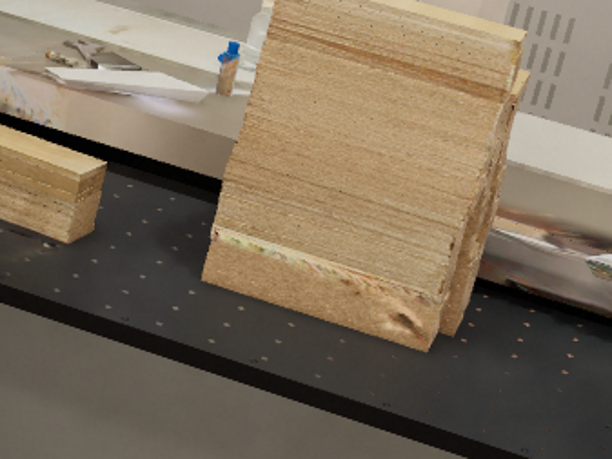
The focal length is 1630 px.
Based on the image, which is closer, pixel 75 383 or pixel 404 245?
pixel 404 245

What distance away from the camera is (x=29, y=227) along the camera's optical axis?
8.584 feet

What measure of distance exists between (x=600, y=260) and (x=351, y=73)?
1.833ft

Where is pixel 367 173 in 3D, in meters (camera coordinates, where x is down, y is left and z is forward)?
(-0.086, -0.094, 2.473)

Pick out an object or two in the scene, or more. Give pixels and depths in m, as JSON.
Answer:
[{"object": "flat white slab", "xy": [124, 84], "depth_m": 3.058}]

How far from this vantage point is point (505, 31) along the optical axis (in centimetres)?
242.5

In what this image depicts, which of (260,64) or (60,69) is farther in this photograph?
(60,69)

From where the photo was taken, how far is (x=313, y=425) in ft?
8.390

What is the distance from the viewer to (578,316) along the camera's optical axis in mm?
2821

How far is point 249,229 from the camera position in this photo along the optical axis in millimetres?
2546

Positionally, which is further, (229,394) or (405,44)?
(229,394)

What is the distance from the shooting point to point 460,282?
2.577 metres

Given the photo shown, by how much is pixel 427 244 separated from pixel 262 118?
0.318 m

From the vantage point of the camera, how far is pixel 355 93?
245.2cm

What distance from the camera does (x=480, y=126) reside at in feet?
7.931

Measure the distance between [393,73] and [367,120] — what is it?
0.081 m

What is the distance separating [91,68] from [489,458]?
1263 mm

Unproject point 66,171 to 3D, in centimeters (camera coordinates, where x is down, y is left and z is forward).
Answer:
(-9.2, 38.0, 256.6)
